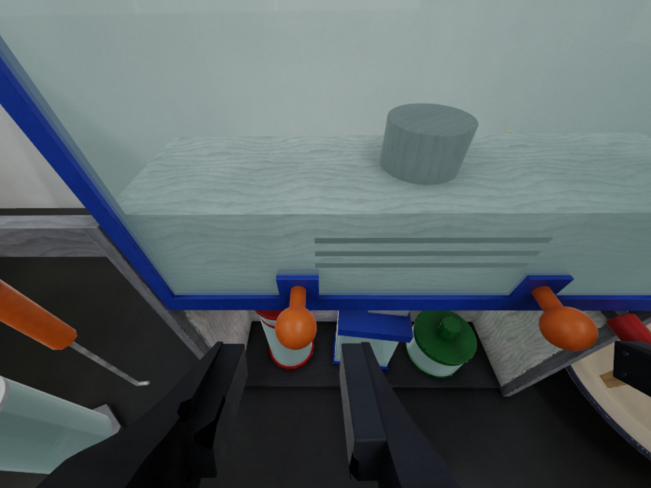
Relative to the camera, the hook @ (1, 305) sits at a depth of 13.0cm.
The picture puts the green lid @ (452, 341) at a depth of 29.8cm.
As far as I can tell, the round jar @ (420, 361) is 31.2cm from the camera.
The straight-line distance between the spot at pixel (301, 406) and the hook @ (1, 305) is 27.2cm.
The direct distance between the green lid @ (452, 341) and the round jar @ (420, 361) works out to 4.4cm.
